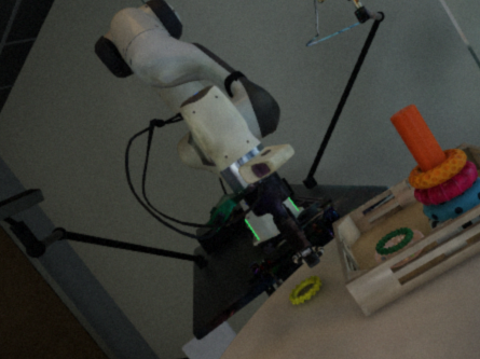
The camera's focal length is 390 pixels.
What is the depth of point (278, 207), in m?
0.657
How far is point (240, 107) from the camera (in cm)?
72.2
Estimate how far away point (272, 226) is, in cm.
112.6
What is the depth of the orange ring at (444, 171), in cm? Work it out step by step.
Actual span ≈ 8.7 cm
Opposite edges: (409, 184), (465, 154)
Apparent span = √((465 − 409)² + (184 − 154)²) = 64 px
Distance = focal length × actual span ÷ apparent span = 390 × 8.7 ÷ 64 = 53.0 cm
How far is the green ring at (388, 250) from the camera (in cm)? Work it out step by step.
Actual span ≈ 6.3 cm
Opposite edges: (376, 252), (411, 230)
Apparent span = √((411 − 376)² + (252 − 230)²) = 41 px
Distance = focal length × actual span ÷ apparent span = 390 × 6.3 ÷ 41 = 59.9 cm
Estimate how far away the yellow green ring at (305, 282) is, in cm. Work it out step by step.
Actual span ≈ 6.6 cm
Opposite edges: (292, 303), (318, 277)
Apparent span = √((318 − 292)² + (303 − 277)²) = 37 px
Distance = focal length × actual span ÷ apparent span = 390 × 6.6 ÷ 37 = 69.6 cm
